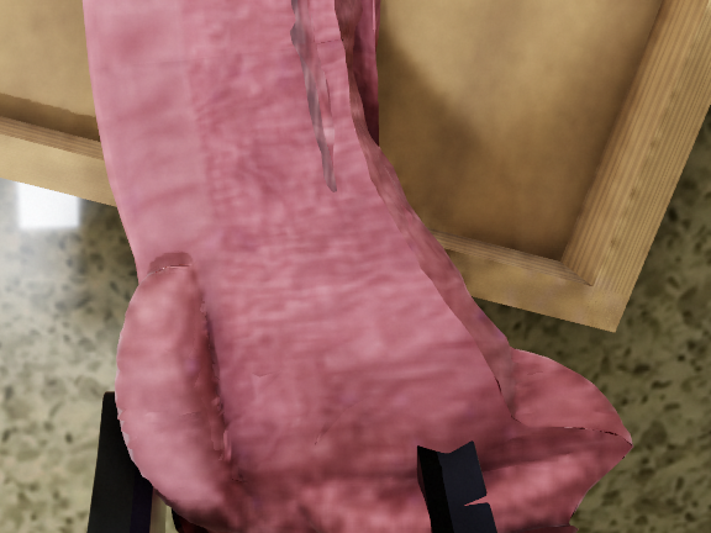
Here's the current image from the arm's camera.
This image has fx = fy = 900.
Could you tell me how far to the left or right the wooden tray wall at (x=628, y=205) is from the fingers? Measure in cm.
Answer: 6.9 centimeters to the right
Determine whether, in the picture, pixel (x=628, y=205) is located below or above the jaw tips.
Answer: above
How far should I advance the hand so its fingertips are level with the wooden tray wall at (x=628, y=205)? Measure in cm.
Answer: 5.9 centimeters
